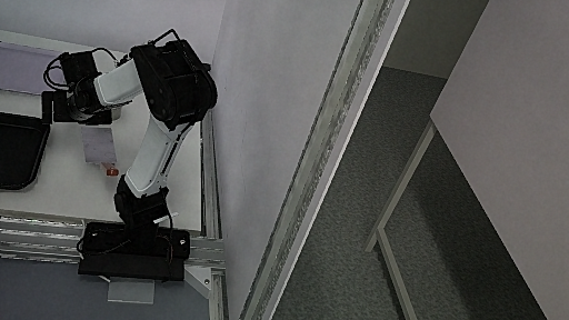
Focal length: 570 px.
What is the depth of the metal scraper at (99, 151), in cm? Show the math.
Physical size: about 6.9 cm
Edge pixels: (84, 154), (114, 149)
Size in the image = sqrt((114 - 84)^2 + (154 - 149)^2) = 30 px
Distance from the camera = focal length * physical size / size in the image = 570 * 6.9 / 30 = 131.1 cm
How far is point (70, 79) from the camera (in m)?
1.09
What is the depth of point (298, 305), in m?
2.12
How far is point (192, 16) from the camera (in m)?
1.69
